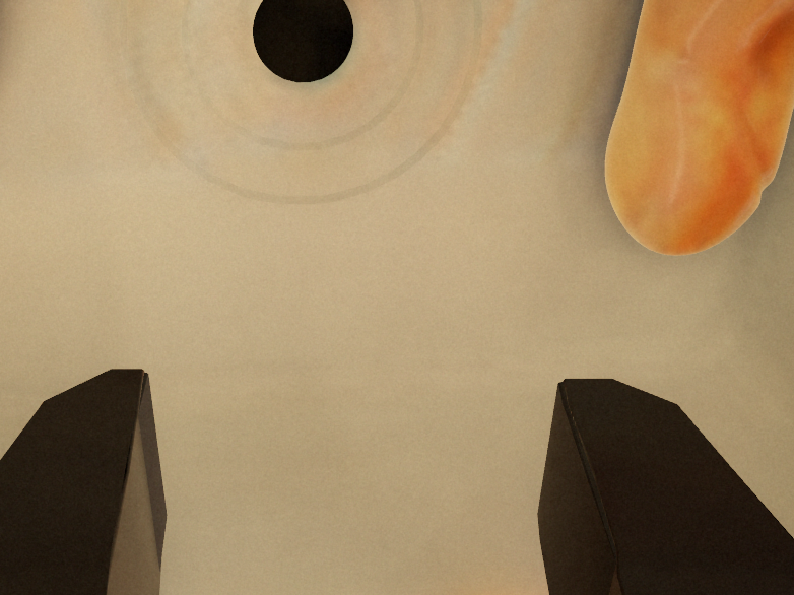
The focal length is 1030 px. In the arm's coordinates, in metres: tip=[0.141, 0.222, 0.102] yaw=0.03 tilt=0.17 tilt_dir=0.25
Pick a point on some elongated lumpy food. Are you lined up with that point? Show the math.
Elongated lumpy food: at (697, 125)
Spot straight below the gripper: (263, 132)
Offset right in the picture ≈ 0.066 m
Offset up in the picture ≈ 0.009 m
Picture right, in the arm's axes = (cos(yaw), sin(yaw)) = (cos(0.03), sin(0.03)) = (1.000, 0.030)
Picture up, in the arm's axes = (-sin(yaw), cos(yaw)) = (-0.030, 1.000)
Move = offset right · picture right + offset up · picture up = 0.066 · (1.000, 0.030) + 0.009 · (-0.030, 1.000) = (0.066, 0.011) m
Goal = tip + move = (0.141, 0.222) + (0.066, 0.011) = (0.207, 0.233) m
Distance to move = √(0.066² + 0.011²) = 0.067 m
Lined up (within 0.02 m)? 0.067 ≥ 0.02, so no
